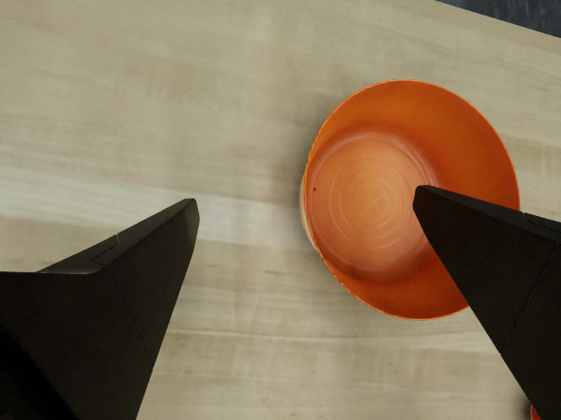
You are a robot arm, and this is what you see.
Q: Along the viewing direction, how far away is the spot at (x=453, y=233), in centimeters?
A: Looks like 8.9 centimeters.
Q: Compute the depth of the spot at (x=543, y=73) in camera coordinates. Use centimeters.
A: Around 21.9 centimeters.
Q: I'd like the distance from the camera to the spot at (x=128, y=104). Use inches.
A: I'd estimate 6.1 inches.
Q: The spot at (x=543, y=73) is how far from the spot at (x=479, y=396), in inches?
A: Straight line: 9.8 inches.
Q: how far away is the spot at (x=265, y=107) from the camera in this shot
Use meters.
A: Depth: 0.171 meters.
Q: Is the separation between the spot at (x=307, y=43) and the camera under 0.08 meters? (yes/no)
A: No.
